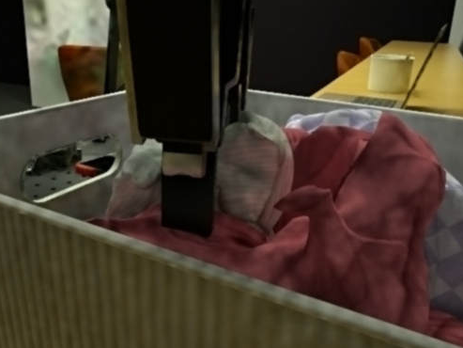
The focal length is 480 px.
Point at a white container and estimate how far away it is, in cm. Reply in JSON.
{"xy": [396, 81], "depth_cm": 138.7}
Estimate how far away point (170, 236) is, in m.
0.196
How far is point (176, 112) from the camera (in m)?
0.161
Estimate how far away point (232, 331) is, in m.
0.148
